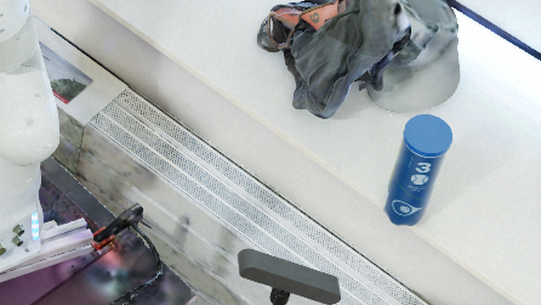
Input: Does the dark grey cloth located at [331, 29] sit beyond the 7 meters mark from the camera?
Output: No
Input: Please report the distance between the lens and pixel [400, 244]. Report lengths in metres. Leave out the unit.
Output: 4.68
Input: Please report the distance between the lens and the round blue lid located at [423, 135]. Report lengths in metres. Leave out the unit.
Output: 4.44
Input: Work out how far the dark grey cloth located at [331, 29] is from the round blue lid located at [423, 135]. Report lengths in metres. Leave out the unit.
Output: 0.24
